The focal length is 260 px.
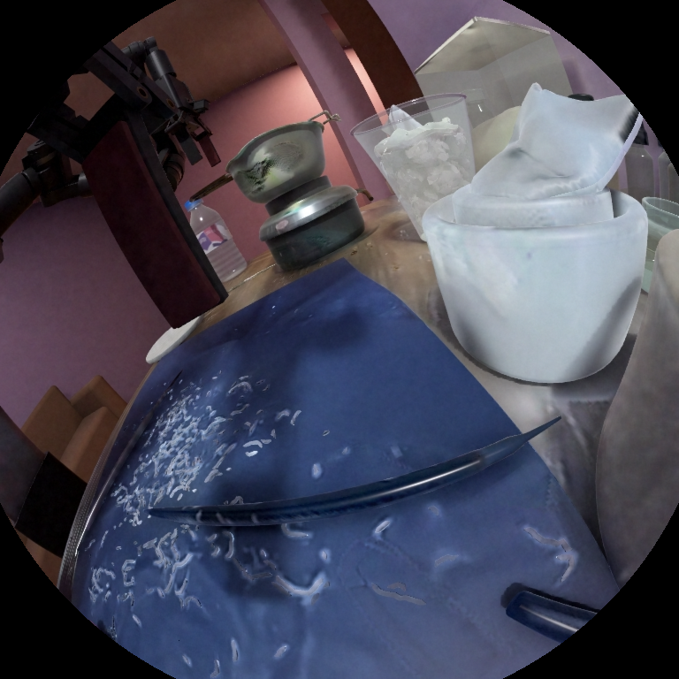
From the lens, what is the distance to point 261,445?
0.093 meters

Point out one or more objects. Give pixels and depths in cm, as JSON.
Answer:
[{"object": "metal melting pot", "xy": [252, 169], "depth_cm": 21.0}, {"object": "white round container", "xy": [525, 248], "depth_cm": 4.4}]

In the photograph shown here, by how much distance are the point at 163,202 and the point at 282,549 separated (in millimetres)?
105

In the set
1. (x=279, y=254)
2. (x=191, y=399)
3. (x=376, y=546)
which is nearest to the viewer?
(x=376, y=546)

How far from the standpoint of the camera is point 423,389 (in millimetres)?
85

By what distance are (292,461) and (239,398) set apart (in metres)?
0.057

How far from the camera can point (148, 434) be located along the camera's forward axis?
0.134m

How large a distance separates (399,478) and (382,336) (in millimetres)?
71

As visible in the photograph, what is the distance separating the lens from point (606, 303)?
39 mm

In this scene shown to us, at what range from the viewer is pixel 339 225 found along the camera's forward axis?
263mm

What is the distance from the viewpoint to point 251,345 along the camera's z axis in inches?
6.64

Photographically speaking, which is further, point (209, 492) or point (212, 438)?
point (212, 438)

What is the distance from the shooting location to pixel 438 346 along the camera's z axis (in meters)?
0.098

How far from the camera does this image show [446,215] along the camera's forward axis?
88 millimetres

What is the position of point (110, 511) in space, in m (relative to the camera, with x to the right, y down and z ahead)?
(-0.137, 0.102, 0.086)

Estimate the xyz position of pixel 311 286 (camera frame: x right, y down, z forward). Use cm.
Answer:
(-2.3, -4.3, 20.8)

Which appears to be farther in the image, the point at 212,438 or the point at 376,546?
the point at 212,438

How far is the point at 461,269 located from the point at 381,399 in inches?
2.02
